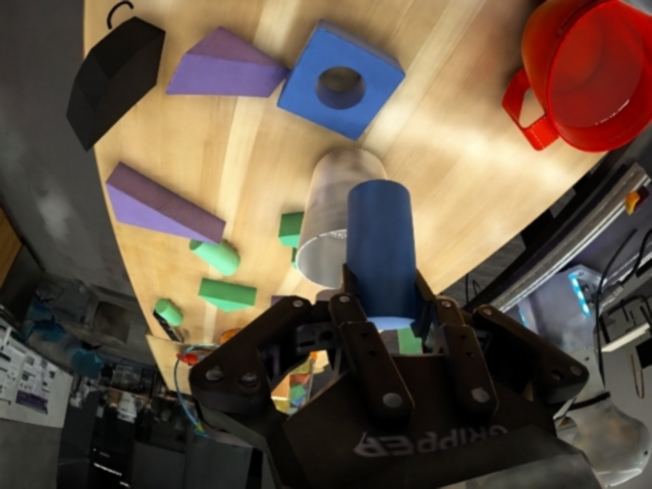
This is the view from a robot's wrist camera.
### Is the black case at [104, 71] nearer the camera than the green triangle block at [237, 297], or is it the reverse?
A) the black case B) the green triangle block
A) the black case

### Work out how far the purple wedge block at [211, 64] is from the camera's viewpoint.
A) 177 millimetres B) 81 millimetres
A) 177 millimetres

### Give me the depth of the purple triangle block at [127, 203].
A) 1036 millimetres B) 318 millimetres C) 574 millimetres D) 1872 millimetres
B) 318 millimetres

### The point at [136, 269] or the small blue block at [382, 299], farther from camera?
A) the small blue block at [382, 299] B) the point at [136, 269]
B) the point at [136, 269]

### In this image, is the point at [312, 226] over 400 millimetres away from the camera?
A) Yes B) No
B) No

### Does the point at [442, 57] lie farther from the camera than the point at [325, 272]?
A) No B) Yes
A) No

### between the point at [160, 21] and the point at [200, 130] which is further from camera
A) the point at [160, 21] B) the point at [200, 130]
B) the point at [200, 130]

### Find the depth of the point at [508, 169].
A) 311 millimetres B) 543 millimetres C) 102 millimetres D) 178 millimetres
A) 311 millimetres

